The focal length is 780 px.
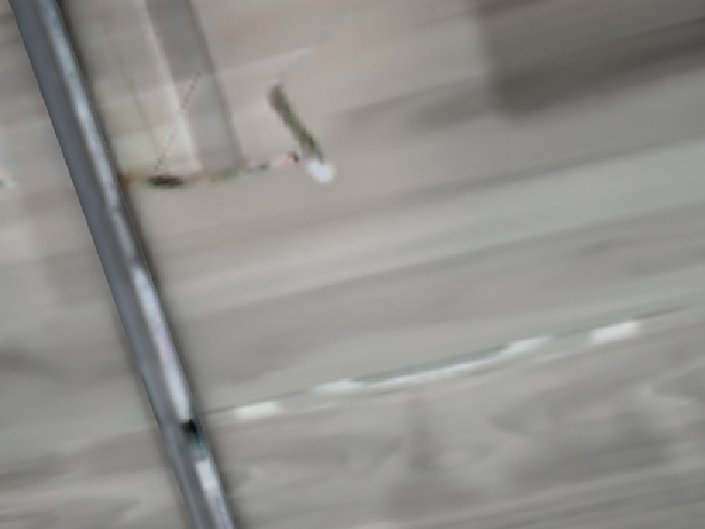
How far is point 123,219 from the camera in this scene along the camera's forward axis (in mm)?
401

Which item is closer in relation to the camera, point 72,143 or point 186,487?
point 72,143

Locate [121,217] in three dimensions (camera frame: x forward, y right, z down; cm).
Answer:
(40.0, -11.9, -2.4)

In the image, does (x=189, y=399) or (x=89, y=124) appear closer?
(x=89, y=124)

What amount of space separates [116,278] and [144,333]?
3.2 cm

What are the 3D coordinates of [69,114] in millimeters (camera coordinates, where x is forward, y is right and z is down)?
(388, -141, -74)

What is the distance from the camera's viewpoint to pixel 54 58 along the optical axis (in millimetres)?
384

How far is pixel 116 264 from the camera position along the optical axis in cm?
39.9

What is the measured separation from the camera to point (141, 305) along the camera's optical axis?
1.326 feet

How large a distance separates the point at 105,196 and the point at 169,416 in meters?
0.120

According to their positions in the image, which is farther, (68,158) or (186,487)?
(186,487)

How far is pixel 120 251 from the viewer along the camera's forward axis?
0.399m

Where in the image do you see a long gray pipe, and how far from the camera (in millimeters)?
(45, 23), 382 millimeters

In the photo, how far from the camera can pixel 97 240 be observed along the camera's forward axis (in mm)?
399

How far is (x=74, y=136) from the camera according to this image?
0.389 metres

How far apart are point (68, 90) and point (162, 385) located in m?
0.157

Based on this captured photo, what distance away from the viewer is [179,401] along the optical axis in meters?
0.414

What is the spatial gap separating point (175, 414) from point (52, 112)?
0.167 m
